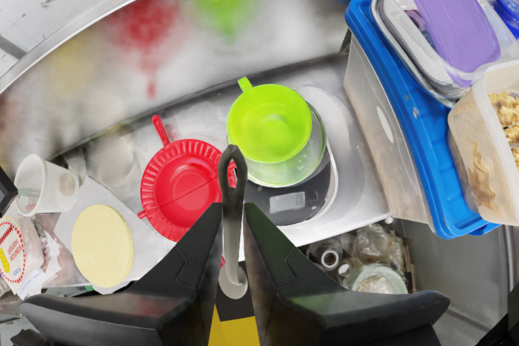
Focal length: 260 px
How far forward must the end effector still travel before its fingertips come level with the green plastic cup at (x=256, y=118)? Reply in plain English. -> Around 0.287m to go.
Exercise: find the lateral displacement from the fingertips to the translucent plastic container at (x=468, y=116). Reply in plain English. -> Just about 0.208m to the right.
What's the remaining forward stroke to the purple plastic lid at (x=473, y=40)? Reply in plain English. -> About 0.115m, forward only.
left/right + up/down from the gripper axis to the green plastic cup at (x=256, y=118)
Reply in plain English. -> To center the green plastic cup at (x=256, y=118) on the tool axis, the gripper moves 0.041m to the right and 0.039m down.
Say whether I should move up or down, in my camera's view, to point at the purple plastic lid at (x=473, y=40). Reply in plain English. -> Camera frame says up.
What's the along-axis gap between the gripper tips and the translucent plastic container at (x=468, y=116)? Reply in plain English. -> 0.071m or so.
